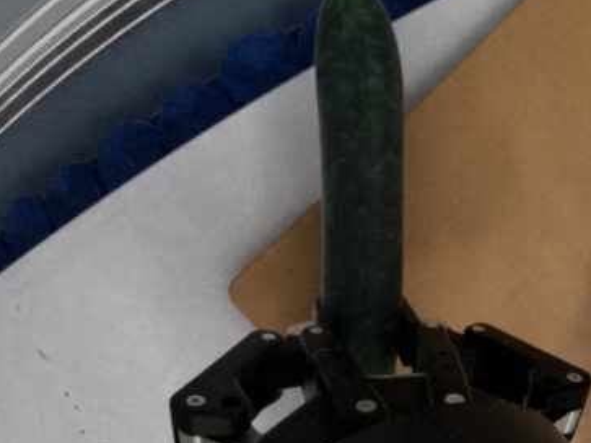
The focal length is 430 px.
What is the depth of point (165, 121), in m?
0.402
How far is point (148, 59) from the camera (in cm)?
54.5
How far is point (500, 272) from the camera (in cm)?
21.7
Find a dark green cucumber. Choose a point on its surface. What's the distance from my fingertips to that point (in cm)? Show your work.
Where the fingertips would meet: at (357, 314), depth ≈ 20.4 cm
Dark green cucumber: at (350, 271), depth ≈ 17.5 cm
Forward = object depth − fingertip depth = 17.5 − 20.4 = -2.9 cm
Right of the fingertips ≈ -0.9 cm
Down from the fingertips ≈ -2.8 cm
Total distance = √(forward² + right² + down²) = √((-2.9)² + (-0.9)² + (-2.8)²) = 4.1 cm
